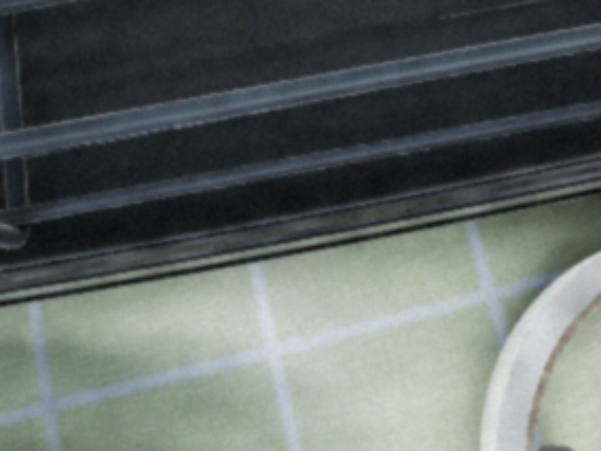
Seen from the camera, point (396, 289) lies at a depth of 162 mm.
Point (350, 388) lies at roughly 160 mm from the camera.
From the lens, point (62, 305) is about 168 mm away.
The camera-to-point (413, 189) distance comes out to 151 mm.
